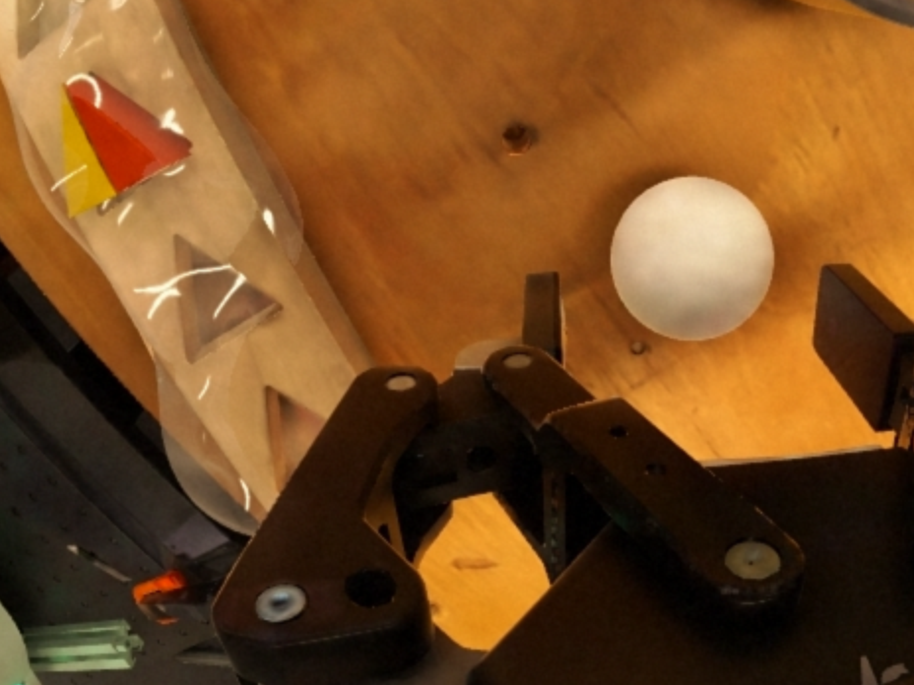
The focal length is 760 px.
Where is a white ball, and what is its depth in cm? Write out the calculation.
Location: (712, 270)
Endpoints: (610, 258), (774, 258)
Apparent size = 774 - 610 = 164 px
True size: about 3.8 cm
Distance = focal length * true size / apparent size = 760 * 3.8 / 164 = 17.6 cm
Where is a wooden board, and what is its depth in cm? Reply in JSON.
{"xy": [138, 166], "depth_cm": 16.3}
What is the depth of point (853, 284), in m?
0.148
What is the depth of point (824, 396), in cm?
22.3
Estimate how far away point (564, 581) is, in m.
0.079
